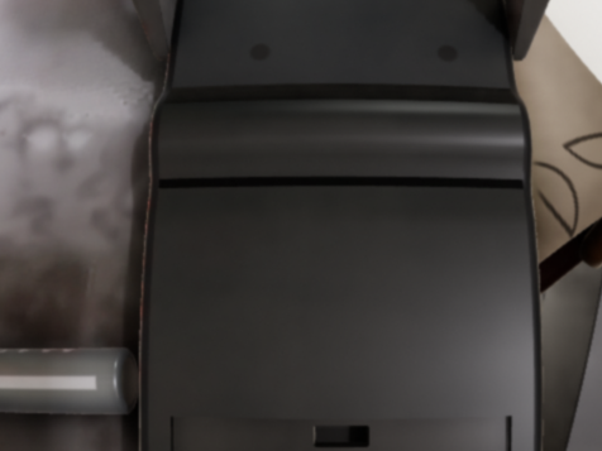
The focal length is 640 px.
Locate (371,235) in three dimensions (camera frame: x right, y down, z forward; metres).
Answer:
(0.013, 0.002, 0.117)

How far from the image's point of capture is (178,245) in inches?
4.65

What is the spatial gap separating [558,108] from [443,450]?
1.136ft

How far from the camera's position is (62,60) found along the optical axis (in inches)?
6.05

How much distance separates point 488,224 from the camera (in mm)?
116

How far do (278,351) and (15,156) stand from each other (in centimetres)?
8.7

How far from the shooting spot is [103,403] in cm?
12.3

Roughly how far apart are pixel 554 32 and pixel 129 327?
0.394 meters

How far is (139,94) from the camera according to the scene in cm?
15.0

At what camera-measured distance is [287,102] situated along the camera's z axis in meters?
0.123

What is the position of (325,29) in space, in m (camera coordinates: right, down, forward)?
(0.005, -0.042, 0.134)

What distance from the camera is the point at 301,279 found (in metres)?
0.115

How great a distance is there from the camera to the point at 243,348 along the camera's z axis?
4.43 inches
